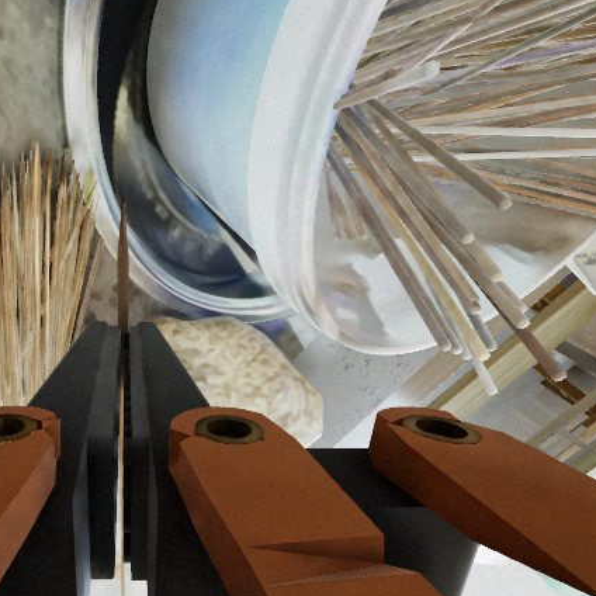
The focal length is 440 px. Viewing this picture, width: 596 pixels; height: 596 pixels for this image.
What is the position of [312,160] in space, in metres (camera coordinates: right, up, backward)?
(-0.003, 0.047, -0.193)

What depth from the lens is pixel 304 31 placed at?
0.635 feet

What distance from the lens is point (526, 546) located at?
31 millimetres

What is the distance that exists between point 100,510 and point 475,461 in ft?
0.119

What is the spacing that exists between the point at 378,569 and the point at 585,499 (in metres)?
0.018

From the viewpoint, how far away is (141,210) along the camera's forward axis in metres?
0.392

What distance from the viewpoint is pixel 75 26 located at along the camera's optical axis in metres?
0.259

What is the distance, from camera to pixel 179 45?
29.8 cm

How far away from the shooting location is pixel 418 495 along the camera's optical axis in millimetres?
38

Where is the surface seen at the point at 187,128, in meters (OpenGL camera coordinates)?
(-0.079, 0.101, -0.300)

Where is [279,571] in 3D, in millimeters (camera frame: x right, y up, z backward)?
(-1, -14, -21)

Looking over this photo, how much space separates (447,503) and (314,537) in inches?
0.60

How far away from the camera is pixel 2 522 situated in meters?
0.019

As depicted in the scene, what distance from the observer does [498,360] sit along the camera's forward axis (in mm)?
1813

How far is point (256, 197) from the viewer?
0.225 metres
